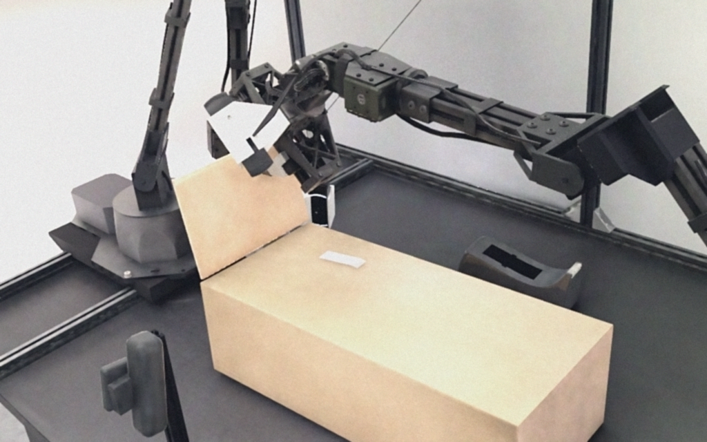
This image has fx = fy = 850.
| less depth (pixel (168, 266) vs pixel (380, 53)) | pixel (380, 53) |
| estimated 3D distance, the light tan box at (364, 338) to pixel (320, 409) | 113 millimetres |
| the light tan box at (364, 338) distance from lens | 861 millimetres |
| pixel (73, 258) vs pixel (330, 284) closest | pixel (330, 284) |
| pixel (326, 402) z-depth | 907 millimetres |
| pixel (195, 329) observed depth | 1127 millimetres |
